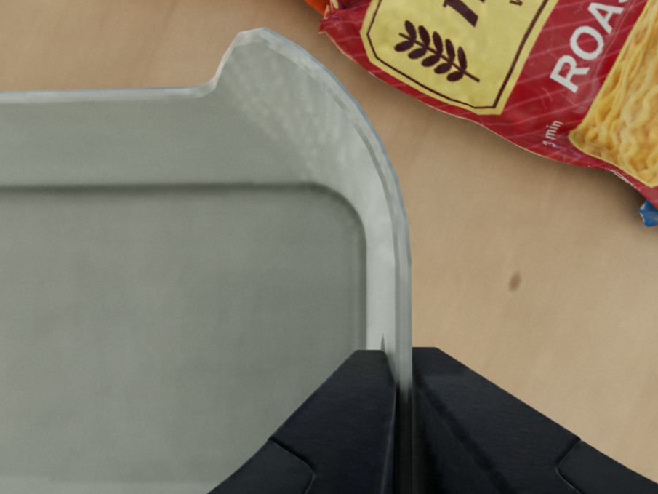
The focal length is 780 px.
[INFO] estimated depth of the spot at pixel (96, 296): 0.18m
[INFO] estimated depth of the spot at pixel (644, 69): 0.22m
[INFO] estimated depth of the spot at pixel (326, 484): 0.06m
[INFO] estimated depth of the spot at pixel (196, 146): 0.15m
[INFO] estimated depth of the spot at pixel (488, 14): 0.21m
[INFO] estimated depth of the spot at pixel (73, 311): 0.18m
